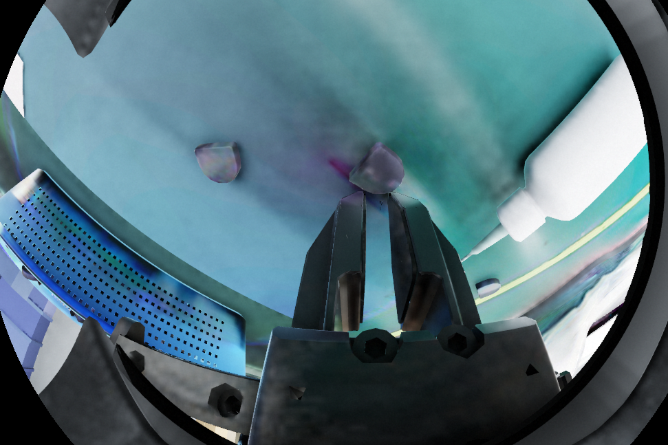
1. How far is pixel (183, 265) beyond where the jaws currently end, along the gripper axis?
1.4 cm
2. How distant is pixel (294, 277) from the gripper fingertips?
7.9 cm
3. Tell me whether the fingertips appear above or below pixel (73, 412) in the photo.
Above
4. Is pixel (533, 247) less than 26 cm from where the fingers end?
Yes
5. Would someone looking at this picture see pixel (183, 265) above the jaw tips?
No
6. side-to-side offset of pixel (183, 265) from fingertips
14.2 cm to the left
